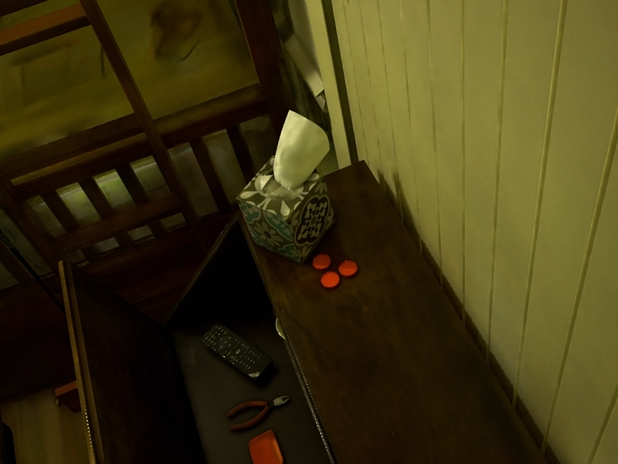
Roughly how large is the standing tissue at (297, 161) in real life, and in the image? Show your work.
Actual size ≈ 11.9 cm
Endpoints: (287, 188), (312, 122)
Apparent size = sqrt((312 - 287)^2 + (188 - 122)^2) = 71 px
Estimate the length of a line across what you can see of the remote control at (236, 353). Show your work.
Actual size ≈ 5.5 cm
Endpoints: (230, 362), (245, 340)
Apparent size = sqrt((245 - 230)^2 + (362 - 340)^2) = 27 px
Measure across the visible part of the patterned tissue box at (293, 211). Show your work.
Actual size ≈ 16.8 cm
Endpoints: (251, 180), (324, 235)
Apparent size = sqrt((324 - 251)^2 + (235 - 180)^2) = 91 px
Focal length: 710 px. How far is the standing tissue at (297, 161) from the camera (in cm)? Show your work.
Depth = focal length * actual size / apparent size = 710 * 11.9 / 71 = 119.0 cm
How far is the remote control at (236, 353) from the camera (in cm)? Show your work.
Depth = focal length * actual size / apparent size = 710 * 5.5 / 27 = 144.6 cm
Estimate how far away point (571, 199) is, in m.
0.664
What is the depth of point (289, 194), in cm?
120.1
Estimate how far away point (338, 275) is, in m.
1.242
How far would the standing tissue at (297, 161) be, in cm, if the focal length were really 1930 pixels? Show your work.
Depth = focal length * actual size / apparent size = 1930 * 11.9 / 71 = 323.5 cm
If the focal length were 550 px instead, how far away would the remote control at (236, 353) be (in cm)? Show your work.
Depth = focal length * actual size / apparent size = 550 * 5.5 / 27 = 112.0 cm
